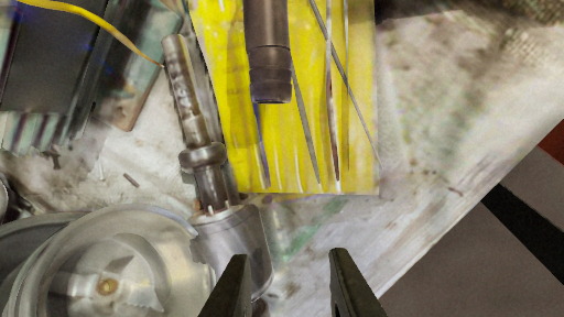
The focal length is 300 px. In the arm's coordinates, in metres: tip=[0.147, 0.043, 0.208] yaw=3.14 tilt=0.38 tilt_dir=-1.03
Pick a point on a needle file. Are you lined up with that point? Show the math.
Needle file: pixel (306, 133)
Spot straight below the gripper: (318, 162)
Gap right in the picture ~ -0.007 m
Gap up in the picture ~ 0.020 m
Picture right, in the arm's axes = (cos(yaw), sin(yaw)) = (cos(3.14), sin(3.14)) = (-1.000, 0.002)
Picture up, in the arm's axes = (-sin(yaw), cos(yaw)) = (-0.002, -1.000)
Move = gap right * picture right + gap up * picture up = -0.007 * (-1.000, 0.002) + 0.020 * (-0.002, -1.000) = (0.007, -0.020) m
New position = tip + move = (0.147, 0.043) + (0.007, -0.020) = (0.154, 0.023) m
Distance to move = sqrt(0.007**2 + (-0.020)**2) = 0.021 m
Lined up (within 0.02 m)? 0.021 >= 0.02, so no
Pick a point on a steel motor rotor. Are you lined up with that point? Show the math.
Steel motor rotor: pixel (245, 229)
Spot straight below the gripper: (318, 162)
Gap right in the picture ~ -0.046 m
Gap up in the picture ~ -0.039 m
Picture right, in the arm's axes = (cos(yaw), sin(yaw)) = (cos(3.14), sin(3.14)) = (-1.000, 0.002)
Picture up, in the arm's axes = (-sin(yaw), cos(yaw)) = (-0.002, -1.000)
Move = gap right * picture right + gap up * picture up = -0.046 * (-1.000, 0.002) + (-0.039) * (-0.002, -1.000) = (0.046, 0.039) m
New position = tip + move = (0.147, 0.043) + (0.046, 0.039) = (0.193, 0.082) m
Distance to move = sqrt(0.046**2 + 0.039**2) = 0.060 m
Lined up (within 0.02 m)? 0.060 >= 0.02, so no
